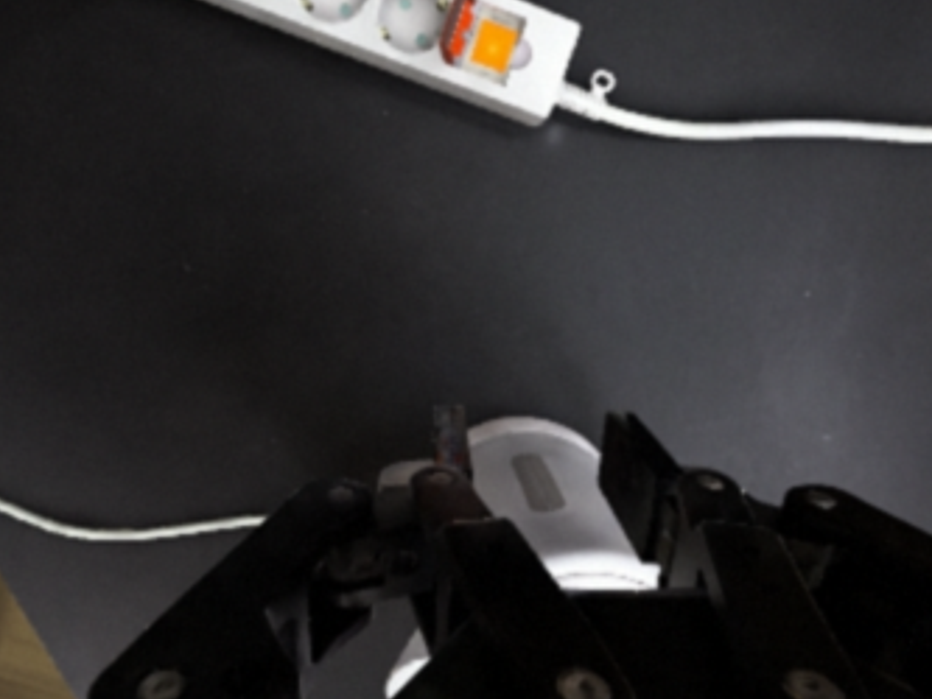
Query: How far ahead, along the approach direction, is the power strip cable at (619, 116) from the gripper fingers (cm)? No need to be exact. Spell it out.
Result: Twenty-four centimetres
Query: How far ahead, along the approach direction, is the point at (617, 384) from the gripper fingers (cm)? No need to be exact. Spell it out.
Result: Twenty-four centimetres
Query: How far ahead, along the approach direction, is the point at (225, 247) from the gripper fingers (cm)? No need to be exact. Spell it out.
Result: Twenty-six centimetres
